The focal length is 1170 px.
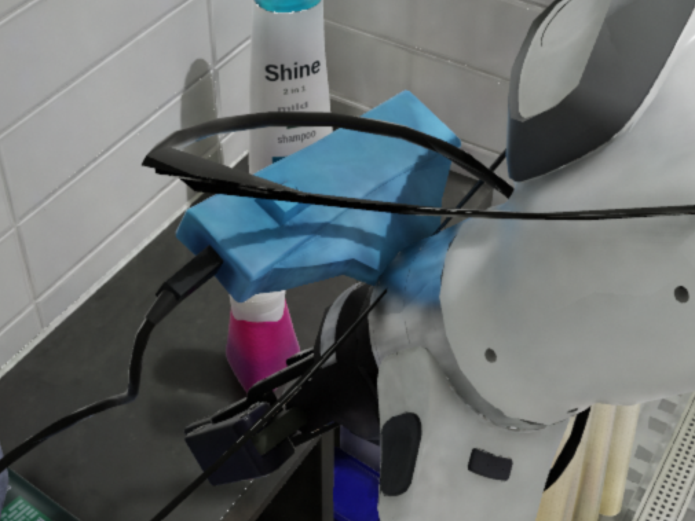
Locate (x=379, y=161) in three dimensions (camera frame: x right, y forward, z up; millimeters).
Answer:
(13, 490, 41)

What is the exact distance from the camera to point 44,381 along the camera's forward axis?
85.2cm

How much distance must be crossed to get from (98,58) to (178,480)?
0.30 meters

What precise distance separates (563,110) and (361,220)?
4.13 inches

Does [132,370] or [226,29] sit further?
[226,29]

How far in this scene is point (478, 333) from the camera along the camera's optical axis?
41.7cm

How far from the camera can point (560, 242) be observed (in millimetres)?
381

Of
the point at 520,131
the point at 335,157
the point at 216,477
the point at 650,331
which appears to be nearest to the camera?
the point at 650,331

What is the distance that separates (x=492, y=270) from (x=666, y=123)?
0.262 ft

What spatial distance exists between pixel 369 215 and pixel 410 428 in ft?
0.30

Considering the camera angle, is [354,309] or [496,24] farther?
[496,24]

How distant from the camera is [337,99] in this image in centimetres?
106.2

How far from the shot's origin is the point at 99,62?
2.720 ft

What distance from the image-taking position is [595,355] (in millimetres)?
380

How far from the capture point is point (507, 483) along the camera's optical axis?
17.66 inches

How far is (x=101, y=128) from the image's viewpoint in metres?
0.86

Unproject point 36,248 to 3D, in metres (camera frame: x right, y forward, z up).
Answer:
(-0.221, 0.842, 0.009)
